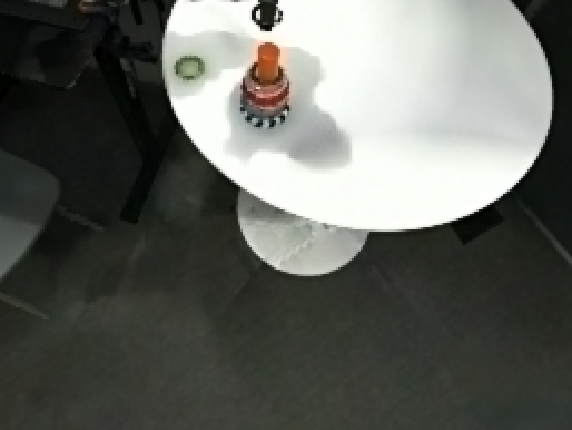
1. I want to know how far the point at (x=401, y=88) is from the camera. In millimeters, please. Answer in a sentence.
I'd estimate 942 millimetres.
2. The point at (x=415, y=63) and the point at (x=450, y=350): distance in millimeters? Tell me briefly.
1257 millimetres or so.
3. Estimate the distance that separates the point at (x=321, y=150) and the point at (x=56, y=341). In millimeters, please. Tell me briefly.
1394 millimetres
